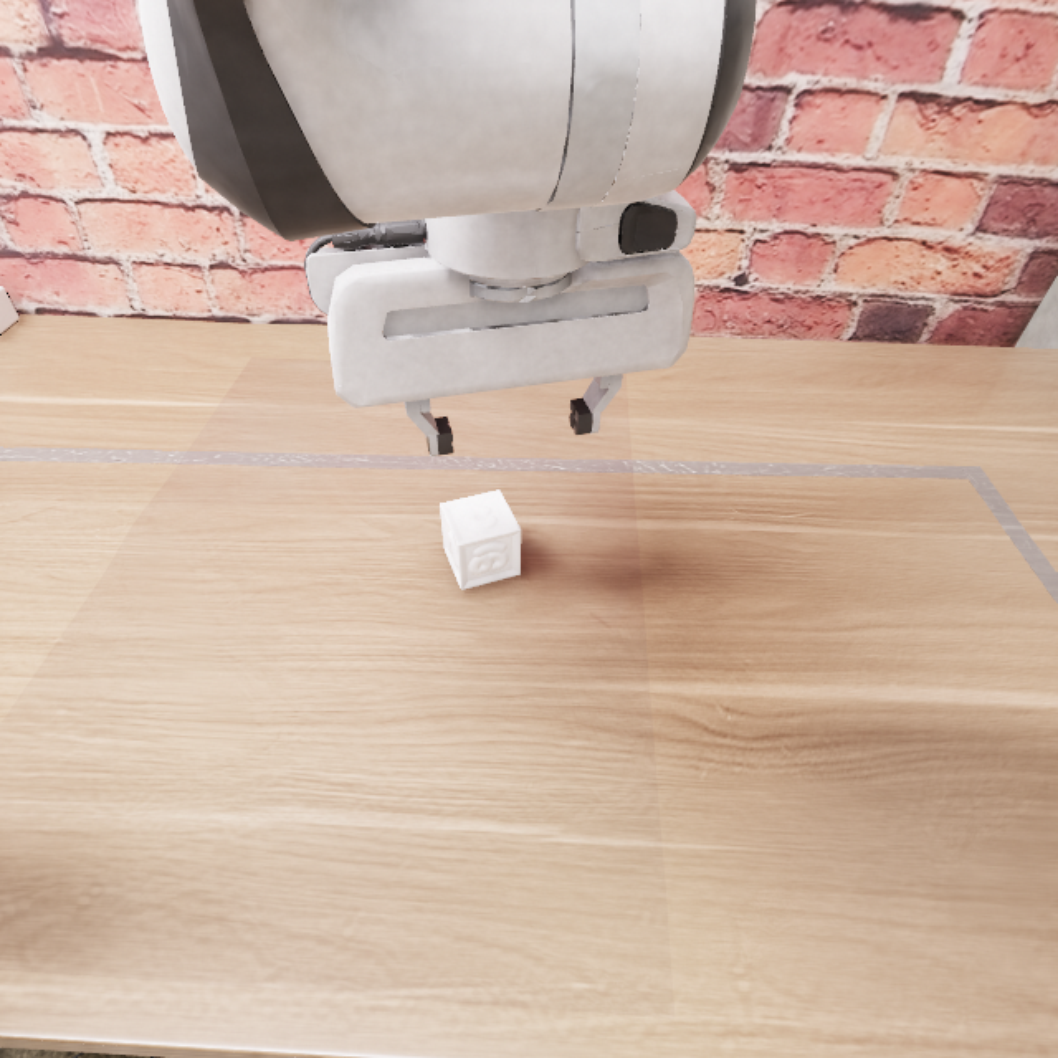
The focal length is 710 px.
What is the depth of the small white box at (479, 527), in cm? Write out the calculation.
Actual size ≈ 7.1 cm
Opposite edges: (471, 496), (493, 581)
Size in the image = √((493 - 471)² + (581 - 496)²) = 88 px
Depth = focal length · actual size / size in the image = 710 · 7.1 / 88 = 57.3 cm
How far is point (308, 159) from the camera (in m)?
0.193
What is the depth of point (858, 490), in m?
0.665
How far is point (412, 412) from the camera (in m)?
0.400
